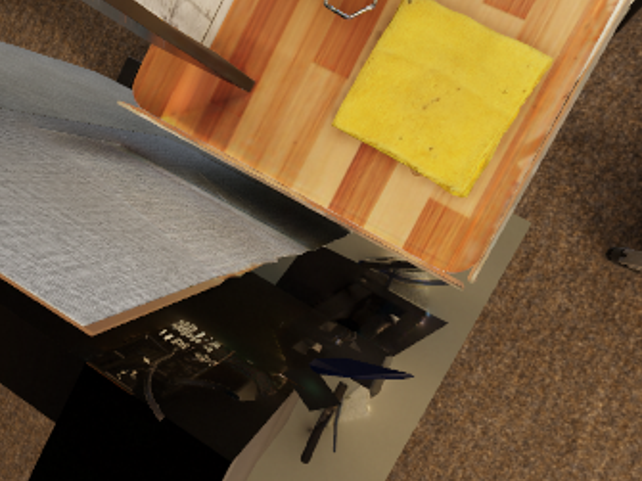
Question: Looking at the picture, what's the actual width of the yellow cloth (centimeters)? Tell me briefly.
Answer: Somewhere near 10.4 centimeters.

